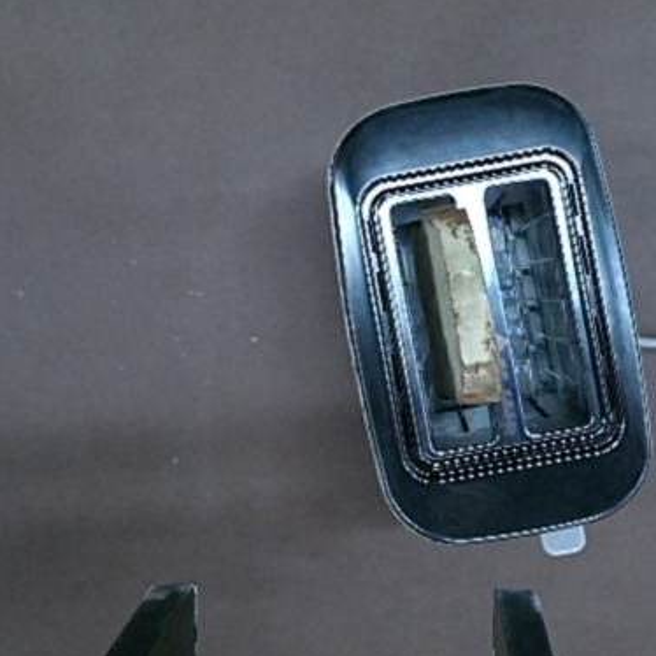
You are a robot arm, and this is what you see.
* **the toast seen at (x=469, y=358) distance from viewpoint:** 16.8 inches
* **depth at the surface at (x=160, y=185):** 26.1 inches
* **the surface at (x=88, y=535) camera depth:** 26.7 inches
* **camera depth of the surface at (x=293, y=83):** 25.5 inches
